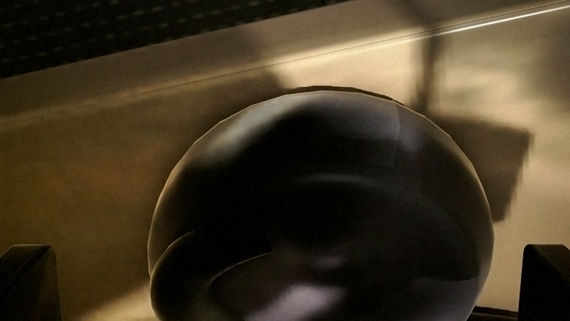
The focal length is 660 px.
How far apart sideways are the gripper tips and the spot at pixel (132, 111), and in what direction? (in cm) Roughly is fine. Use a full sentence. The left-right offset of the spot at pixel (132, 111) with respect to the end effector is 4cm to the left.
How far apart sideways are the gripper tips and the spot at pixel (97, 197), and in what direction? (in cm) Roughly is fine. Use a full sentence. The left-right offset of the spot at pixel (97, 197) with respect to the end effector is 5cm to the left.
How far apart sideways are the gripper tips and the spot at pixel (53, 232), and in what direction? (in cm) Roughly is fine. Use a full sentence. The left-right offset of the spot at pixel (53, 232) with respect to the end effector is 6cm to the left.
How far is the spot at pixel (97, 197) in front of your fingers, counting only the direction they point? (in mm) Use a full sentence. The gripper's remaining advance to be level with the spot at pixel (97, 197) is 36mm.
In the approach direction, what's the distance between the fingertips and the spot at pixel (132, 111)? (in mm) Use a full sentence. Measured along the approach axis, the fingertips are short of the spot at pixel (132, 111) by 27mm.
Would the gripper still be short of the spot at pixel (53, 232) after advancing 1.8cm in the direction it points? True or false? true
